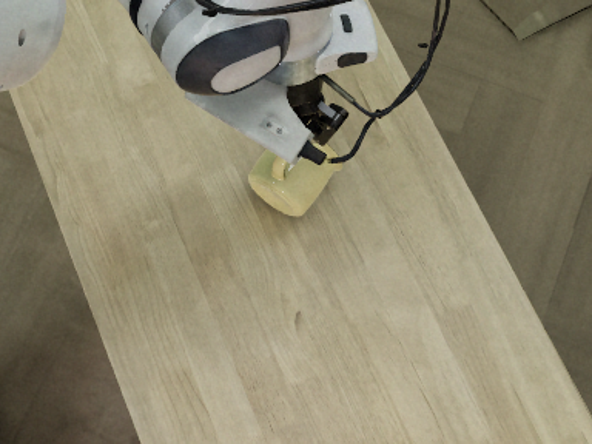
What's the distance from my viewpoint to the spot at pixel (501, 77)?
A. 7.1 ft B. 13.5 ft
Answer: A. 7.1 ft
how far is the spot at pixel (544, 440) from the spot at pixel (514, 335) in real life
A. 0.3 ft B. 0.4 ft
Answer: B. 0.4 ft
Can you tell how far the spot at pixel (216, 168) is from the camera?
A. 4.3 ft B. 2.3 ft
Answer: A. 4.3 ft
How far does the camera sit from the spot at pixel (134, 59)?
A. 4.4 ft B. 14.3 ft C. 2.5 ft D. 8.0 ft
Answer: A. 4.4 ft
Guess how far the spot at pixel (514, 335) is from the lens.
A. 4.1 ft B. 8.0 ft C. 2.1 ft D. 15.9 ft
Answer: A. 4.1 ft
What's the distance to the spot at pixel (544, 440) from the camera position?
A. 3.9 ft B. 1.9 ft C. 8.3 ft D. 17.5 ft
Answer: A. 3.9 ft
does the spot at pixel (119, 228) exceed 6 ft in distance from the camera
A. No B. Yes
Answer: A. No
